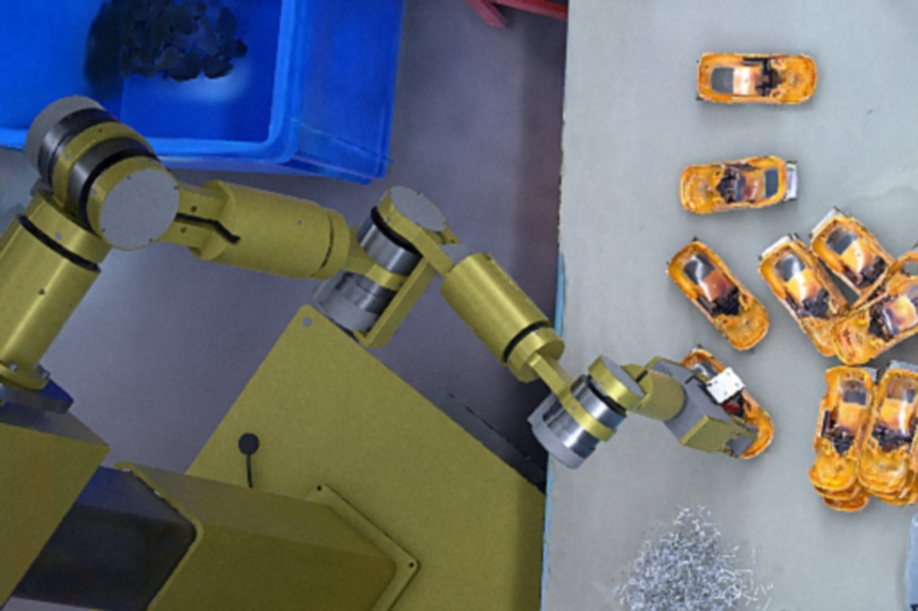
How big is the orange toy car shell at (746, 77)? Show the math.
True size ≈ 13.2 cm
Edge pixels: (697, 77), (817, 79)
Size in pixels = √((817 − 697)² + (79 − 77)²) = 120 px
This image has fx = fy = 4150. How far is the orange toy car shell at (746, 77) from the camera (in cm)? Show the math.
Distance from the camera = focal length × true size ÷ size in pixels = 4150 × 13.2 ÷ 120 = 456.5 cm
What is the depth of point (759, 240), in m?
4.536
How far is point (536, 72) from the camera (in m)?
5.430
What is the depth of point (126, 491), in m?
4.579
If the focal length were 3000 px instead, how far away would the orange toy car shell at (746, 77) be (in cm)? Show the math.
Distance from the camera = focal length × true size ÷ size in pixels = 3000 × 13.2 ÷ 120 = 330.0 cm
